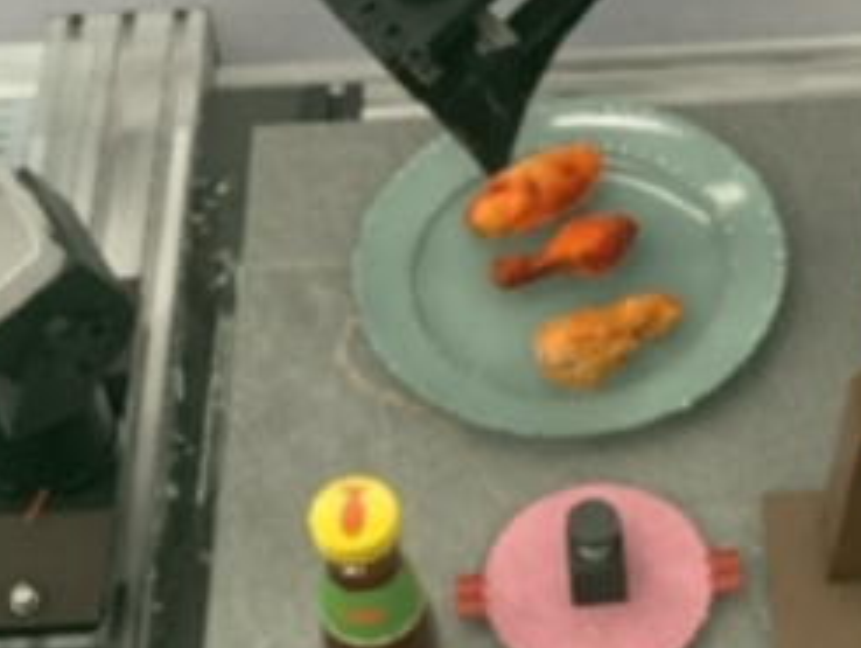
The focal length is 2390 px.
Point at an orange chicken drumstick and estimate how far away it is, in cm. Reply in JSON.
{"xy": [589, 246], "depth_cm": 121.1}
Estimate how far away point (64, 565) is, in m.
1.099
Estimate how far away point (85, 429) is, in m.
1.110
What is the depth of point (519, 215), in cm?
124.2
